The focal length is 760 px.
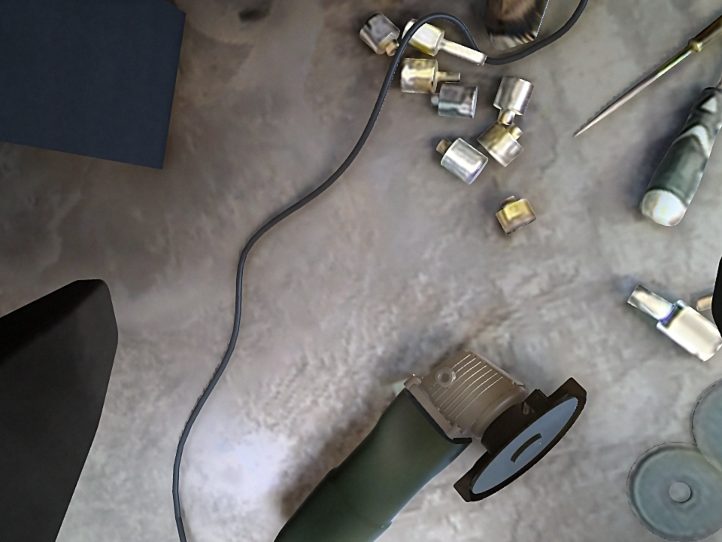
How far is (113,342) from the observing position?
11.0 cm

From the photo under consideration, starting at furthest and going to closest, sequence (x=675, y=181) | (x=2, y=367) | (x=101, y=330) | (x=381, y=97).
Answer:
(x=381, y=97)
(x=675, y=181)
(x=101, y=330)
(x=2, y=367)

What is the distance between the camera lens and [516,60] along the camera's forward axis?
24.14 inches

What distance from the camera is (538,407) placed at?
57.8 centimetres

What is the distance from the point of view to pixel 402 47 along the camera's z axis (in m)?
0.60

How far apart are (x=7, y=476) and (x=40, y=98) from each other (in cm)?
48.6

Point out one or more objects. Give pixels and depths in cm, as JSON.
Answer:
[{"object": "thin awl", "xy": [696, 43], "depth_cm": 57.9}, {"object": "dark handled screwdriver", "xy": [696, 144], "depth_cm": 56.8}, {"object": "angle grinder", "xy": [466, 400], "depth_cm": 57.8}, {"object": "cutting disc", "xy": [703, 497], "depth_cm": 60.5}]

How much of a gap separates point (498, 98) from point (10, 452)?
1.852 ft

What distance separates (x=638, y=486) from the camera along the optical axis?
2.020 feet

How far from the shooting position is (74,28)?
53.1 centimetres

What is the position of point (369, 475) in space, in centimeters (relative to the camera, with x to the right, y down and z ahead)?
(0.7, 16.1, 60.3)

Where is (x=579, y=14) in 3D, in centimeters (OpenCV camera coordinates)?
(16.7, -19.6, 58.8)

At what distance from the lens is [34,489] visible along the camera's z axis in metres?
0.09

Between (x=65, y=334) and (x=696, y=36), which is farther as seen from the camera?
(x=696, y=36)

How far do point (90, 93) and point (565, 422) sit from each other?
1.455ft

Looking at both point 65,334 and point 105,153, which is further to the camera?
point 105,153

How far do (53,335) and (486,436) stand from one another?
0.51 metres

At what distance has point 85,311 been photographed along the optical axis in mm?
99
